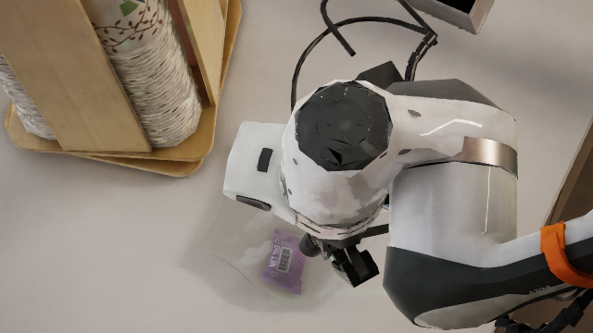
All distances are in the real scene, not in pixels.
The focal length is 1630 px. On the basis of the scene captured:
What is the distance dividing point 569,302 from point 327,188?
57.13 inches

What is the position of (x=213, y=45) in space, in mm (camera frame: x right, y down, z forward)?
(-86, -126, 1695)

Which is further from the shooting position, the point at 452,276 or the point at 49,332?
the point at 49,332

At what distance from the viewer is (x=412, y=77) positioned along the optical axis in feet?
4.437

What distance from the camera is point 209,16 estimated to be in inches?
65.14

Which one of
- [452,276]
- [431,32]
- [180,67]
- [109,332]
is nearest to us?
[452,276]

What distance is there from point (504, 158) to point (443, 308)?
122mm

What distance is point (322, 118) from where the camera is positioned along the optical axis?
1.168 m

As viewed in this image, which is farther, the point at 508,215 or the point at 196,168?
the point at 196,168

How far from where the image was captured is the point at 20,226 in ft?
5.749

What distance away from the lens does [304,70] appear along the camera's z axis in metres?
1.786

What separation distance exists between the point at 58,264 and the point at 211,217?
0.170 m

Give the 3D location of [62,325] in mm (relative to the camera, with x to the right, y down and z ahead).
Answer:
(-247, 167, 1717)

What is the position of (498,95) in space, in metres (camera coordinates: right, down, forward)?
(0.218, -0.077, 1.764)

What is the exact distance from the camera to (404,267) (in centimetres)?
118.4

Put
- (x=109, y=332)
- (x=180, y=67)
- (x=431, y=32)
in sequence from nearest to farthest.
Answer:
(x=431, y=32), (x=180, y=67), (x=109, y=332)

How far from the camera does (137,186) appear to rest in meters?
1.758

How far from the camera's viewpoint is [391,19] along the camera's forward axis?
141.2 cm

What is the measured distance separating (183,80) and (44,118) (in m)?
0.148

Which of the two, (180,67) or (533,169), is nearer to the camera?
(180,67)

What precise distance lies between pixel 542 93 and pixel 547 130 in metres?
0.042

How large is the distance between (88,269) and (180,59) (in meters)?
0.283

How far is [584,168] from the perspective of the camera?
2628 mm
